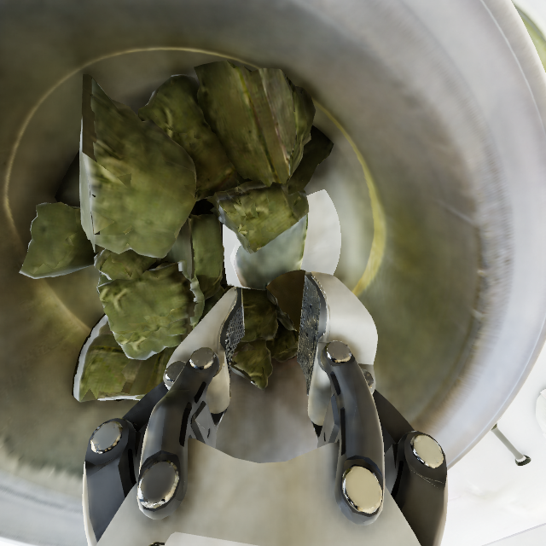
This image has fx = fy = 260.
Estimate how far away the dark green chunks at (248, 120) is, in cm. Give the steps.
Actual span ≈ 4.9 cm
Edge pixels: (239, 175), (258, 69)
Span in the image = √((258 − 239)² + (175 − 69)²) = 108 px
Depth = focal length × actual span / span in the image = 260 × 4.9 / 108 = 11.8 cm
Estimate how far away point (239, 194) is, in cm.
13.6
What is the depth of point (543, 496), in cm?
41.1
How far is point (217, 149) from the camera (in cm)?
13.1
